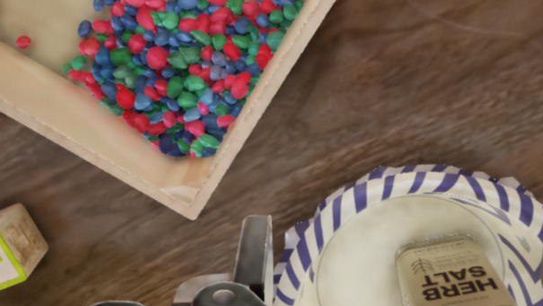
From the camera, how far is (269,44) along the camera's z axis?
27.0 centimetres

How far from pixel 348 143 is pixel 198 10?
0.315 ft

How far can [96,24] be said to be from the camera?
277 millimetres

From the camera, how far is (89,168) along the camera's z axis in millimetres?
313

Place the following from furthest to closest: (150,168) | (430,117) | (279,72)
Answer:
(430,117) → (150,168) → (279,72)

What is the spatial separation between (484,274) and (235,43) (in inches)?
5.93

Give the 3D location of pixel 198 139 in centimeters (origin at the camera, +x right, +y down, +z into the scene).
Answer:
(-3.2, -0.6, 27.7)

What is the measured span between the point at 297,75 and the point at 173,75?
0.191 feet

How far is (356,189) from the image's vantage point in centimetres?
27.2

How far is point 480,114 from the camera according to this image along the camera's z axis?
0.983ft

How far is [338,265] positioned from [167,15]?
152mm

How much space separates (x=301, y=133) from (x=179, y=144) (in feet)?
0.206

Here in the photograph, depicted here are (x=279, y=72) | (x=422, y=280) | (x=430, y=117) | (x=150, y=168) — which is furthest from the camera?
(x=430, y=117)

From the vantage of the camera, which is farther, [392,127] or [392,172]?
[392,127]

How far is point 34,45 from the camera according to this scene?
28.6cm

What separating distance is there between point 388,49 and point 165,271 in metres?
0.162

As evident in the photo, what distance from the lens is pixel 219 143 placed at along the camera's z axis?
0.277 m

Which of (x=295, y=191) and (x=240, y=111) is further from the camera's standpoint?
(x=295, y=191)

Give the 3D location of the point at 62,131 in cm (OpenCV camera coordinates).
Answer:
(-8.1, -0.8, 24.3)

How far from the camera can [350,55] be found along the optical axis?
29.2cm

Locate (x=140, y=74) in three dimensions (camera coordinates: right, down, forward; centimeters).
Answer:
(-6.0, -3.6, 28.5)

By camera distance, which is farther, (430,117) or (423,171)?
(430,117)

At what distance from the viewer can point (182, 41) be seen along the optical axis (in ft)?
0.918
